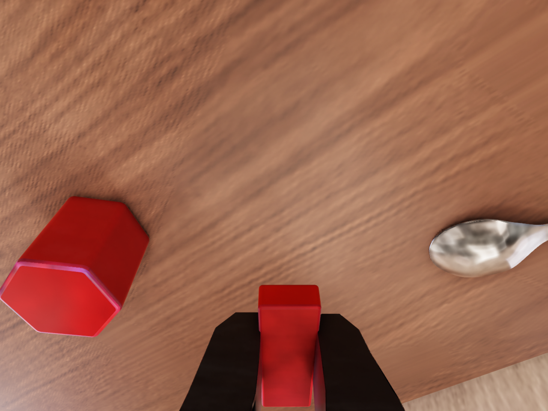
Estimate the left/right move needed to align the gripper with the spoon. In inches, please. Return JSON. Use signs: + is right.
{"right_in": 3.5}
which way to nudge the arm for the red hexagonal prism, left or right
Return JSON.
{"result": "left"}
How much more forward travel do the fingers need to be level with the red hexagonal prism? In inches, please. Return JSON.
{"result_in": 0.6}
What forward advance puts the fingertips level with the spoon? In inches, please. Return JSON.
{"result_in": 1.9}
